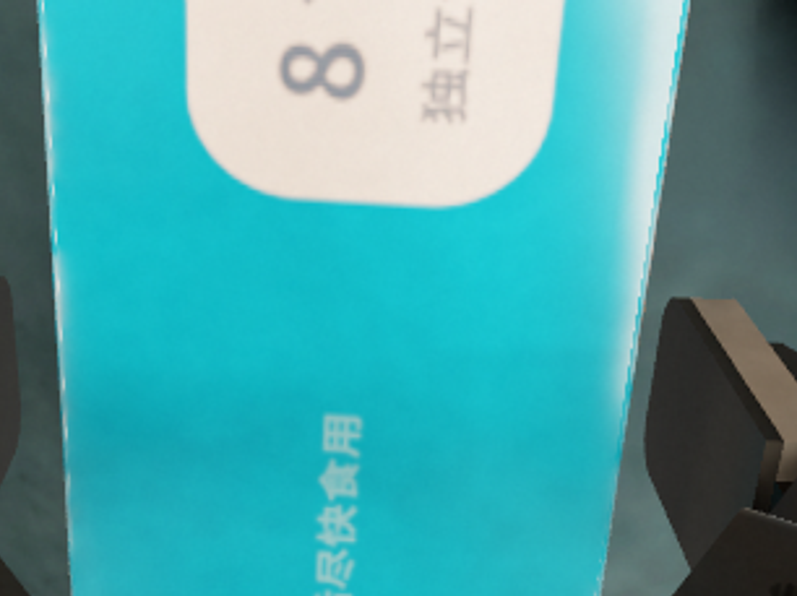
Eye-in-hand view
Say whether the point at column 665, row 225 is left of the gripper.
Nope
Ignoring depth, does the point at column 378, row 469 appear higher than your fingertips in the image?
Nope
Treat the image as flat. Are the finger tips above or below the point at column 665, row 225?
Below
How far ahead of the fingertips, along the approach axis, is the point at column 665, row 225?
4.2 inches
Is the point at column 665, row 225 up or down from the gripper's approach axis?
Down
